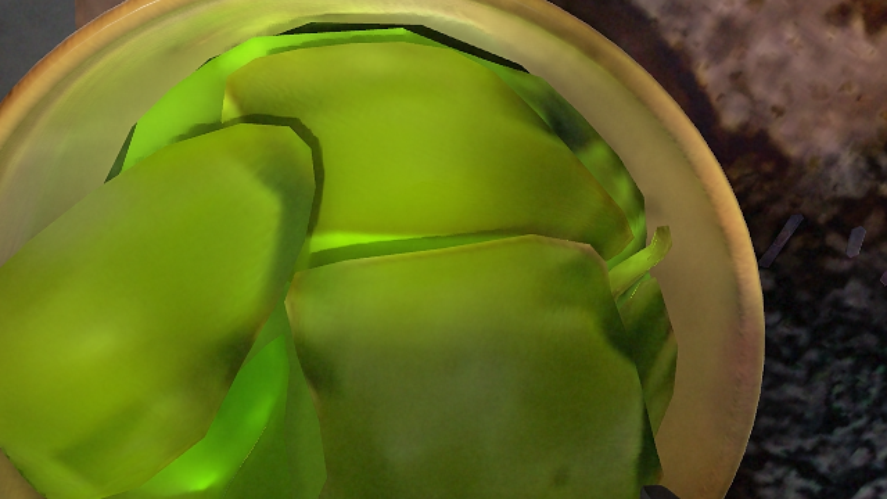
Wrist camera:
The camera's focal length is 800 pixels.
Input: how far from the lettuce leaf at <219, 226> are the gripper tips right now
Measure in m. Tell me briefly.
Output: Around 0.054 metres to the lettuce leaf at <219, 226>.
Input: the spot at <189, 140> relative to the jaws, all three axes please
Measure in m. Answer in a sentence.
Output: It needs 0.035 metres left, 0.052 metres up and 0.017 metres forward.
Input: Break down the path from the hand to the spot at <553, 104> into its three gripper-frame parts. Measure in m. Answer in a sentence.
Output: It needs 0.015 metres right, 0.053 metres up and 0.031 metres forward.
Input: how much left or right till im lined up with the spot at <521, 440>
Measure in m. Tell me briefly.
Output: About 0.009 metres right, I think.
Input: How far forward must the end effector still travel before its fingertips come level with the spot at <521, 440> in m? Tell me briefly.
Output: The spot at <521, 440>: 0.008 metres.
